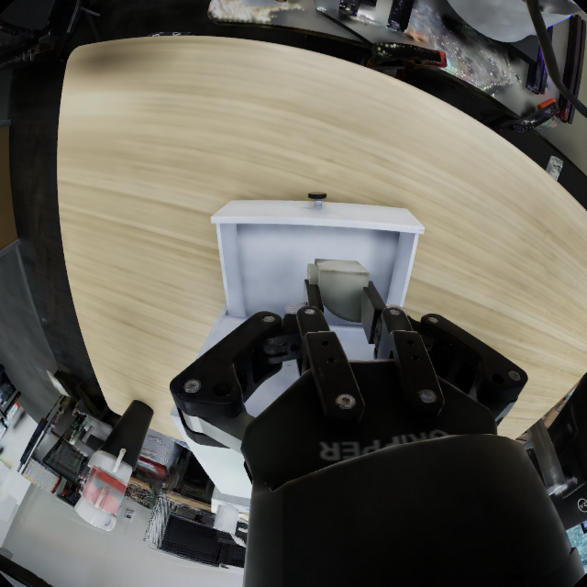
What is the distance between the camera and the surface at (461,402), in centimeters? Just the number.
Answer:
7.6
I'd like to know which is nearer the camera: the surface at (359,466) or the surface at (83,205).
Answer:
surface at (359,466)
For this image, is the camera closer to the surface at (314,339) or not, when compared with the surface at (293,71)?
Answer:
yep
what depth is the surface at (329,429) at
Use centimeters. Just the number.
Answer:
7.0
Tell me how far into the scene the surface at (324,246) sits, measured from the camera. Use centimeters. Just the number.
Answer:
24.5
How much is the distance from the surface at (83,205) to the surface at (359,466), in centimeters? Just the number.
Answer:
35.9
